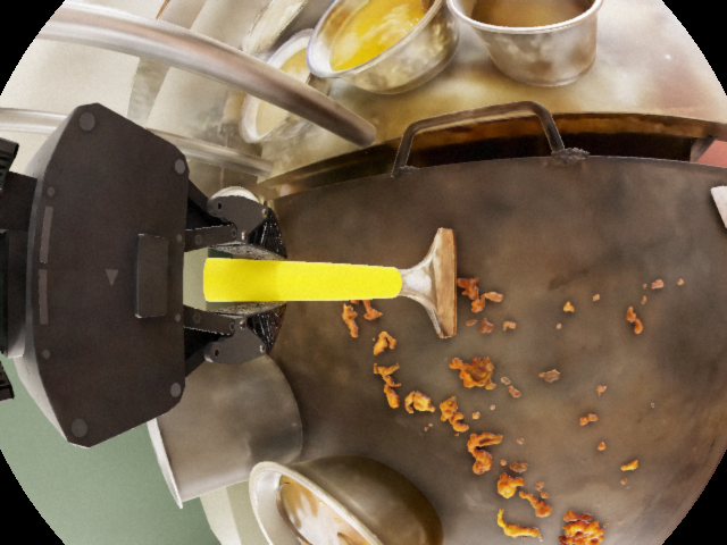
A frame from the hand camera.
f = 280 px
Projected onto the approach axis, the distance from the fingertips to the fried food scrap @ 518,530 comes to 11 mm.
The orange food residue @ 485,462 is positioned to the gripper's right.
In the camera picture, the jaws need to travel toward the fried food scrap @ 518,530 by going down.
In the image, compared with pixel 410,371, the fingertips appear higher.
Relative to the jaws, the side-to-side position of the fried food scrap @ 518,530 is 223 mm right.
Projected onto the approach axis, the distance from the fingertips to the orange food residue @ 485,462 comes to 38 mm.
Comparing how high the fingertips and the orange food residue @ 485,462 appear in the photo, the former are higher.
